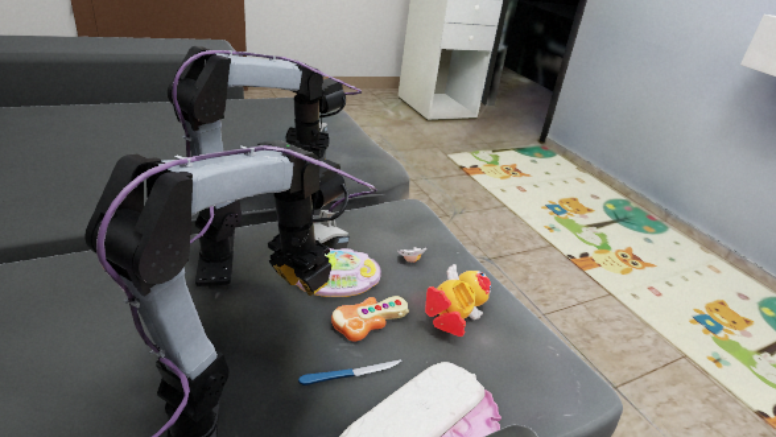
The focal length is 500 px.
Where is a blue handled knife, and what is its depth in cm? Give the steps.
Pixel: (355, 372)
Edges: (298, 381), (399, 362)
Size in the image = sqrt((399 - 298)^2 + (381 - 362)^2) = 103 px
Physical size ≈ 19.0 cm
Distance from the camera = focal length * physical size / size in the image = 500 * 19.0 / 103 = 92.2 cm
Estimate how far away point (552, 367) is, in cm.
103.5
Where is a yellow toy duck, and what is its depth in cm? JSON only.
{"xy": [469, 287], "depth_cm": 110.8}
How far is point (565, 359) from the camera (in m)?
1.060
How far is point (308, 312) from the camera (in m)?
1.062
